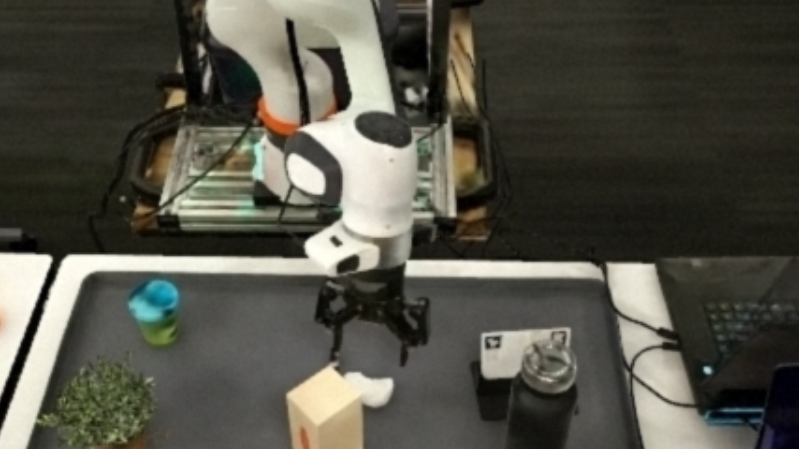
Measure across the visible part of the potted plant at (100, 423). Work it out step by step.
Physical size ≈ 11.3 cm
Edge pixels: (77, 447), (143, 380)
Size in pixels = √((143 − 77)² + (447 − 380)²) = 94 px
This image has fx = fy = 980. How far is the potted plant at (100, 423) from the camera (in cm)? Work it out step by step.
Distance = focal length × physical size / size in pixels = 980 × 11.3 / 94 = 117.8 cm
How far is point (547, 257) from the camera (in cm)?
257.5
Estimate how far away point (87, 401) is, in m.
1.188
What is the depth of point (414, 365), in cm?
138.9
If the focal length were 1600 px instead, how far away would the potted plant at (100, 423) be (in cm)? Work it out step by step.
Distance = focal length × physical size / size in pixels = 1600 × 11.3 / 94 = 192.3 cm
